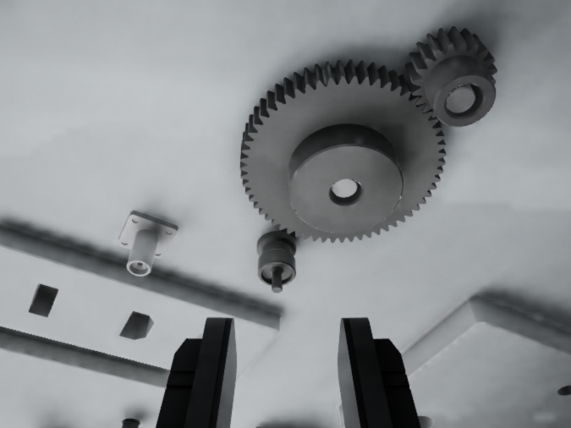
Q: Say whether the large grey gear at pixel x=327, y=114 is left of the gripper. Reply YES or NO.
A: NO
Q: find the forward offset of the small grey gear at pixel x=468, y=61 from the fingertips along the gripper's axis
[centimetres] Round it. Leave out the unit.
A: 4
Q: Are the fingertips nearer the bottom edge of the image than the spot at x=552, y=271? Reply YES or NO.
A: YES
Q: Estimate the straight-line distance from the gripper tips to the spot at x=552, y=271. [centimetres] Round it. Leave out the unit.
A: 13
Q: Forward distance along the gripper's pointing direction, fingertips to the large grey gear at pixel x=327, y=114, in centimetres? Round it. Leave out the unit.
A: 4
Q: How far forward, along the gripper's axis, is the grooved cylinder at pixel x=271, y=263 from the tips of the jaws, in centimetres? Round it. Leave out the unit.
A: 5
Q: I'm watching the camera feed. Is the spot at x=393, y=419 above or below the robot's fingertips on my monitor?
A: below
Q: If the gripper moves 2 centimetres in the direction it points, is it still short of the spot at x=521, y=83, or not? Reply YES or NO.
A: YES
